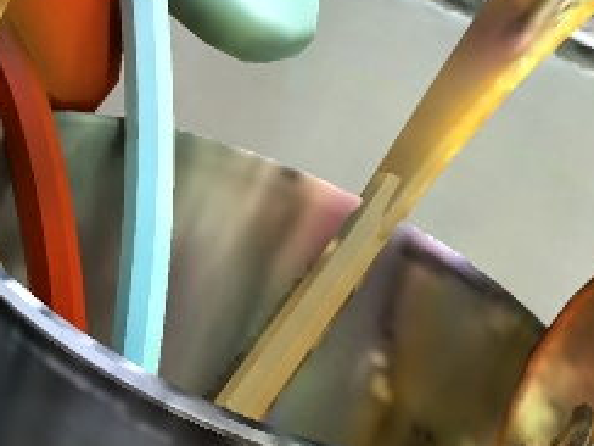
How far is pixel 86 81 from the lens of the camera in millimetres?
366

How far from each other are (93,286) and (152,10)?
63mm

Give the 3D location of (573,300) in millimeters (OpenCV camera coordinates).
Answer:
(54, 15, 328)

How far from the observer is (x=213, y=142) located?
1.234ft

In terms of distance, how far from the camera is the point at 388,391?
383mm

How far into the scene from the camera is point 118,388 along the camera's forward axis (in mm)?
265

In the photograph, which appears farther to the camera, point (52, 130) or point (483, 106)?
point (483, 106)

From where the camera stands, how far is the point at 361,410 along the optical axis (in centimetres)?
38.8

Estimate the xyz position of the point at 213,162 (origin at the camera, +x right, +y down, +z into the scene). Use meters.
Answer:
(-0.019, -0.013, 0.377)

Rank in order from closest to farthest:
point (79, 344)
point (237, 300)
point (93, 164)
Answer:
point (79, 344) < point (93, 164) < point (237, 300)

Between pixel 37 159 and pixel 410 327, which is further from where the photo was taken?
pixel 410 327

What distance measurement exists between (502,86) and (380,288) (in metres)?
0.053

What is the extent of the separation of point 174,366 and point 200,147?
0.182 feet

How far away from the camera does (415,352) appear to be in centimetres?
37.8

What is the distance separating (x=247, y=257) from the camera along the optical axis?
0.387 meters

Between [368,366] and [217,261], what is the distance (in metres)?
0.042

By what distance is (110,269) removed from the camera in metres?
0.381

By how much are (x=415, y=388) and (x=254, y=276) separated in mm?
45

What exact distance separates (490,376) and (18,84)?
11.6cm

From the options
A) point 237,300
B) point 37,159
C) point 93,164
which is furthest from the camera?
point 237,300

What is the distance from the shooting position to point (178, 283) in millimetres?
388

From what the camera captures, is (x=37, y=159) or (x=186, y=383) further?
(x=186, y=383)

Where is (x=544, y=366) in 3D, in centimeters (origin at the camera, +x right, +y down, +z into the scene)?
(4.8, 2.8, 32.5)
